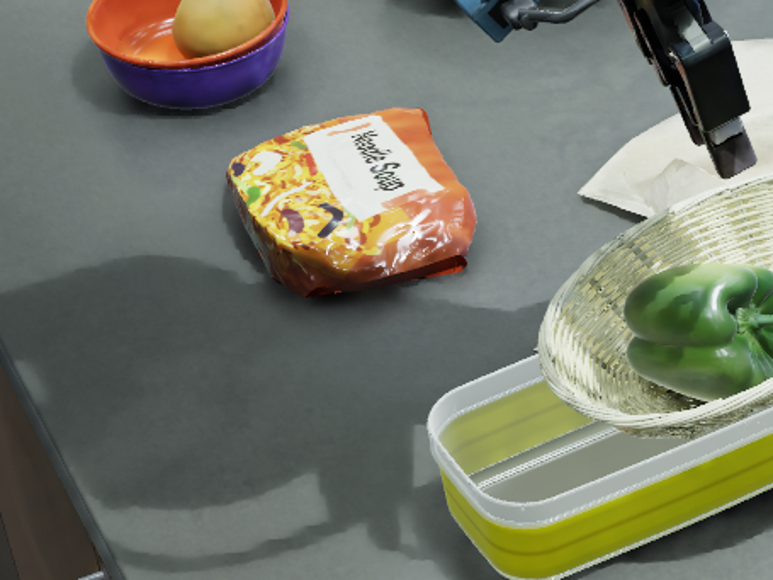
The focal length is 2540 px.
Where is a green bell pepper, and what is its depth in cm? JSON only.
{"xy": [739, 322], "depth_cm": 136.6}
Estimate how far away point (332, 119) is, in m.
1.691
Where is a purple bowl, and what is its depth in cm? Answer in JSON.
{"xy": [184, 94], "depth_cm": 172.9}
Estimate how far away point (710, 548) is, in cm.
140.2
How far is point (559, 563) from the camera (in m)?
1.375
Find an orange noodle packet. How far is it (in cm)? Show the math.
Location: (386, 225)
Edge pixels: (244, 224), (458, 183)
Size in pixels = sqrt((458 - 244)^2 + (224 - 183)^2) = 218 px
True size: about 13.9 cm
Distance = focal length * true size / size in pixels = 2540 * 13.9 / 218 = 162.0 cm
